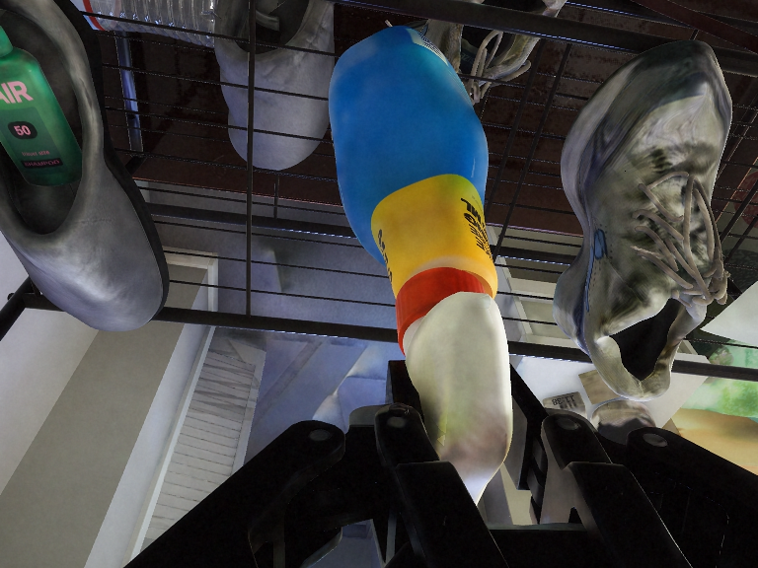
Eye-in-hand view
Ignoring sideways offset, the blue spray bottle near [407, 226] is ahead of the fingertips along the tool axis by 4.7 cm.
Aiming the tool tip at the blue spray bottle near [407, 226] without moving forward requires 0.9 cm left and 4.7 cm up.
To be level with the black shoe rack near [318, 327], the gripper must still advance 30.7 cm.
To be in line with the black shoe rack near [318, 327], the fingertips should slide 6.5 cm left.
The sneaker near [625, 285] sits 23.8 cm from the gripper's fingertips.
